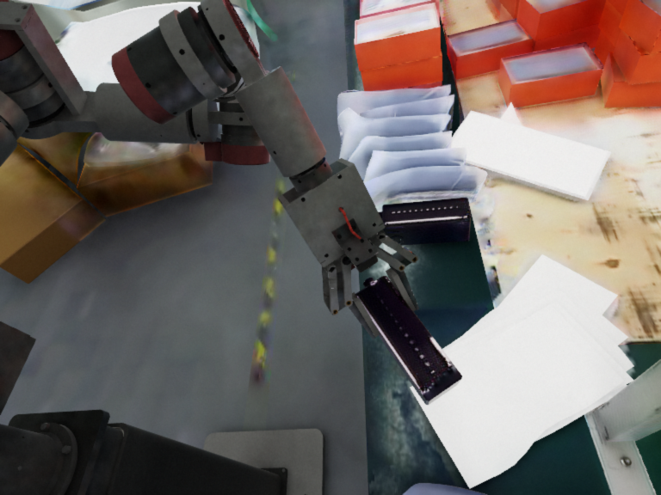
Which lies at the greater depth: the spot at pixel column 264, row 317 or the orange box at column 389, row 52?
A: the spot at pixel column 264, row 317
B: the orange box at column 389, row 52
A
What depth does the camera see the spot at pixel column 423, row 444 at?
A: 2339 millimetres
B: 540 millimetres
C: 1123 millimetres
B
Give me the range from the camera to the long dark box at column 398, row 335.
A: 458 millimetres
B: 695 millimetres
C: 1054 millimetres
A
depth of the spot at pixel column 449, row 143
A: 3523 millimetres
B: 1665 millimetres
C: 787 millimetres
C
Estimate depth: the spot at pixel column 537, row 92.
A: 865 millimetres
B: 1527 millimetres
A
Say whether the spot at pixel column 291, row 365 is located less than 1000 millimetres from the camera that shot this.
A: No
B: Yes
A
